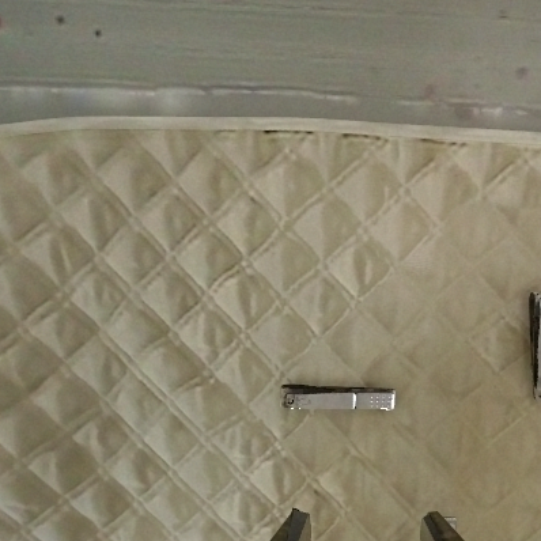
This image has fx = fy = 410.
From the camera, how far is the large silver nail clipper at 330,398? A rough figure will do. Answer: 9 in
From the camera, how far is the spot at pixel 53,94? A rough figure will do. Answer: 12 in
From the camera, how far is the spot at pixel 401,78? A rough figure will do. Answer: 10 in
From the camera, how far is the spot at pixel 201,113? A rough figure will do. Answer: 11 in
